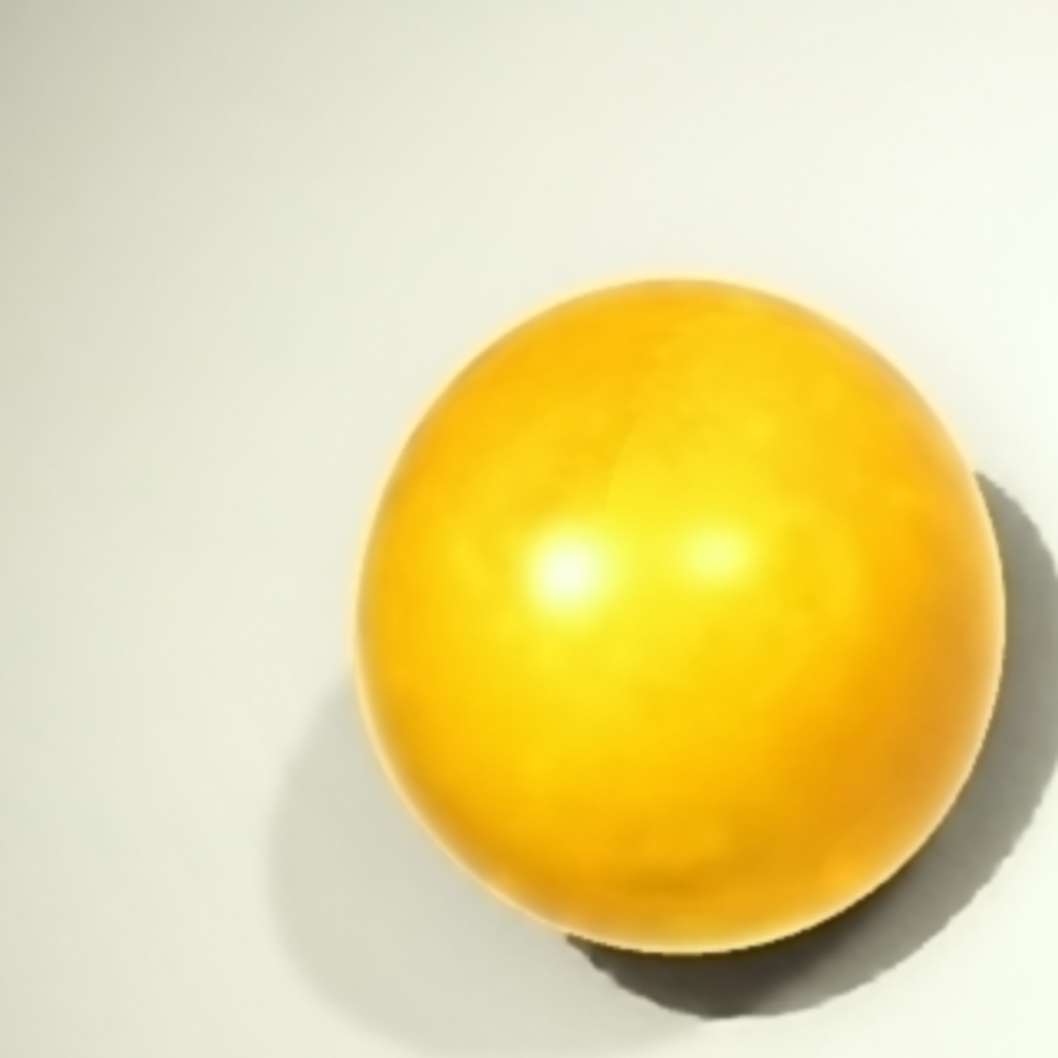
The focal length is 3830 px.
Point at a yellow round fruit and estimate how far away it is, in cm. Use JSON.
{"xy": [561, 624], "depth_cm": 31.7}
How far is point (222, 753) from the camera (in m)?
0.394
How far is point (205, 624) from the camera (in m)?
0.405
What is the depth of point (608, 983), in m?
0.361
